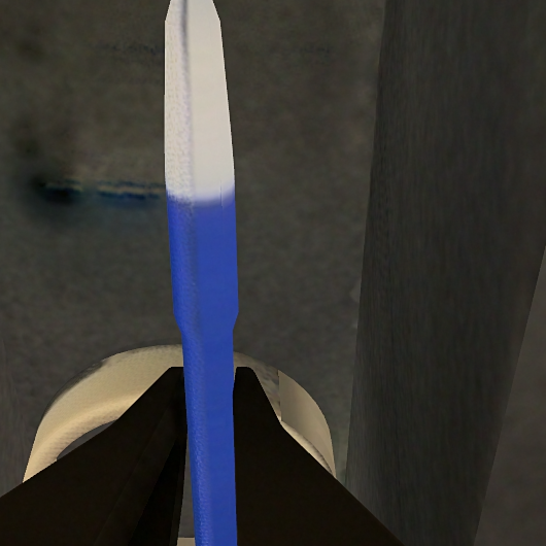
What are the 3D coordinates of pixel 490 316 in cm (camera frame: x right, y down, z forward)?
(2.5, 0.5, 9.1)

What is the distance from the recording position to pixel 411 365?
13.7 centimetres

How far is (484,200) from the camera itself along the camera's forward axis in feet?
0.31

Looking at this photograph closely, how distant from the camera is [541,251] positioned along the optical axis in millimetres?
75

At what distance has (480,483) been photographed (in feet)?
0.32

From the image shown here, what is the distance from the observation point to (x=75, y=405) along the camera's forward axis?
20.0cm

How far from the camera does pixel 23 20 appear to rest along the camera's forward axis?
15.9 cm

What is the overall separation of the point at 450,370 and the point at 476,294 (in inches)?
0.68

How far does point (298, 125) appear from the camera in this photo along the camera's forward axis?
17.4 centimetres

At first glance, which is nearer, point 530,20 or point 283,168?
point 530,20

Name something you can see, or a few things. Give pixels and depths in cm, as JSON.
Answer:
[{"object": "blue pen", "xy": [209, 311], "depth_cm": 13.8}]

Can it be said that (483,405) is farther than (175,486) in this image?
No

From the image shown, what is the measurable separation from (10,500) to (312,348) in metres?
0.12

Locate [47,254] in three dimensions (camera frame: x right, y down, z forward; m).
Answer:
(-0.055, -0.004, 0.191)

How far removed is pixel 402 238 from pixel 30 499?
7.9 cm

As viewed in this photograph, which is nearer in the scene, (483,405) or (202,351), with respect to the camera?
(483,405)

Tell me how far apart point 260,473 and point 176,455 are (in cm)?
4.6

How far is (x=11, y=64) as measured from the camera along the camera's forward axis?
6.45 inches
